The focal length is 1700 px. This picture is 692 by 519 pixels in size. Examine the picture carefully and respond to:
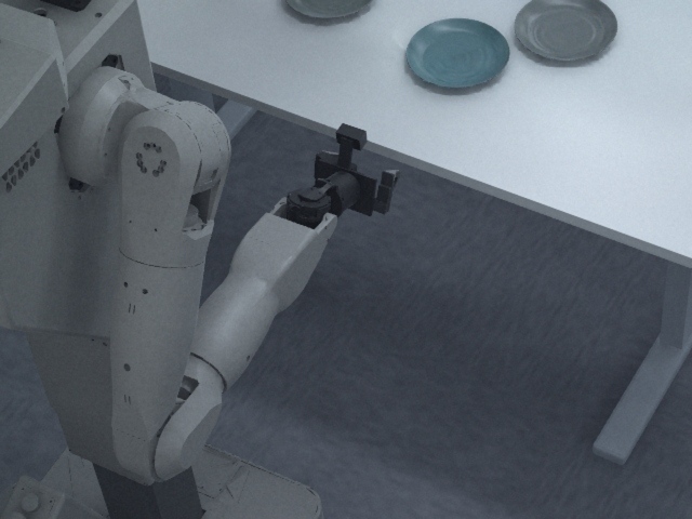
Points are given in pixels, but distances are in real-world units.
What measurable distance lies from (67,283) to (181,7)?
1.03 meters

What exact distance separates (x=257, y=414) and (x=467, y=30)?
0.93 metres

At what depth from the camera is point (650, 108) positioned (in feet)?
9.61

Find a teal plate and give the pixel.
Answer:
[457,58]

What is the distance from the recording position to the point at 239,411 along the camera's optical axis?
3507 mm

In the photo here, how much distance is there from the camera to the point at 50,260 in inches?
88.29

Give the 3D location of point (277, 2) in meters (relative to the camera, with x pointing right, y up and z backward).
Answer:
(-0.129, 0.481, -3.185)

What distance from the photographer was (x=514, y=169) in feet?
9.38

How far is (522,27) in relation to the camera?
3073mm

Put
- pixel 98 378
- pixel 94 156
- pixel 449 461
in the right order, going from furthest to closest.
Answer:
1. pixel 449 461
2. pixel 98 378
3. pixel 94 156

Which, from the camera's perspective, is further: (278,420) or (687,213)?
(278,420)

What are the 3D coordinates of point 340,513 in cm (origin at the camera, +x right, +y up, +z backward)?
(-1.2, -49.6, -332.7)

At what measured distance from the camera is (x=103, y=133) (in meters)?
2.16

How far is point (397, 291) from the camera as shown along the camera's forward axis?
3.69 meters

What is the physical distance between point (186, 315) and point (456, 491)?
4.113 feet

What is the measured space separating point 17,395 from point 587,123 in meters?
1.39

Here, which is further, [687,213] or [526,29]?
[526,29]

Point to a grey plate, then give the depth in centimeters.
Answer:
(555, 26), 307.8 centimeters

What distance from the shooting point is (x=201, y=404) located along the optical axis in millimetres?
2354
